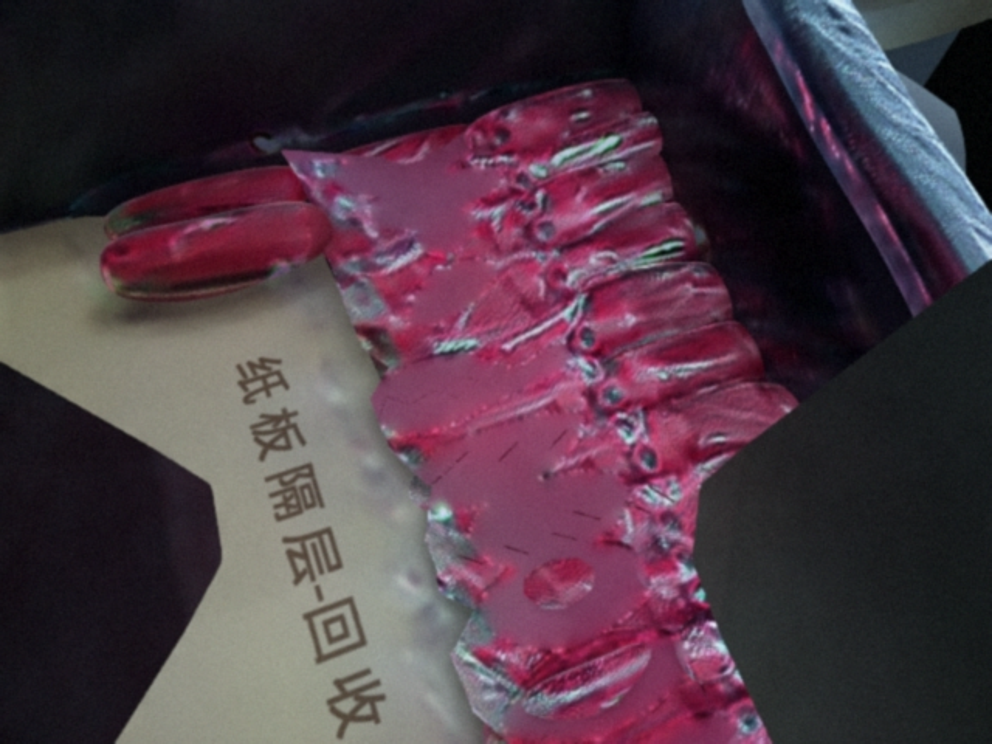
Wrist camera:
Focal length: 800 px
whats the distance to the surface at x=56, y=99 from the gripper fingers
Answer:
40.3 cm.
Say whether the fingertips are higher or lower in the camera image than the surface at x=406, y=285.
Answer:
Lower.
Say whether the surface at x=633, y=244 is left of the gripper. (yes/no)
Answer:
No.
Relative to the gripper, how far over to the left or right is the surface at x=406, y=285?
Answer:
Left by 4.4 cm.
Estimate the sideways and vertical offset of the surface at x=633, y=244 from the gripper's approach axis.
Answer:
Right by 8.6 cm; down by 4.9 cm.
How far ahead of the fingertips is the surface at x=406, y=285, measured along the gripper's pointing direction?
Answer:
33.9 cm.
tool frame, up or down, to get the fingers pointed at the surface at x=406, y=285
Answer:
Down.
